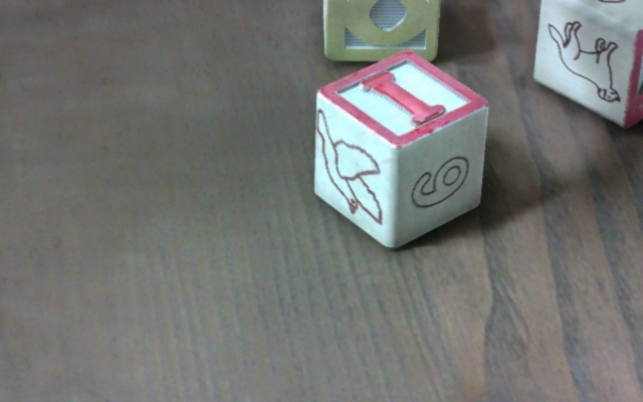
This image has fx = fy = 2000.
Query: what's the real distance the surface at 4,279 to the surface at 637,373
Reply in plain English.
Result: 144 millimeters
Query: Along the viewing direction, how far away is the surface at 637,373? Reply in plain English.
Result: It's roughly 437 millimeters from the lens.
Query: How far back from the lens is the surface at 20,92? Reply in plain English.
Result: Roughly 517 millimeters.
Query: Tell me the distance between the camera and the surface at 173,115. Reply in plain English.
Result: Roughly 511 millimeters.
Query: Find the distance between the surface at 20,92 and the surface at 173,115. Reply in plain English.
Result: 41 millimeters or so.
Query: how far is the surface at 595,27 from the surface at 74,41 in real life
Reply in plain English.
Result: Somewhere around 140 millimeters.
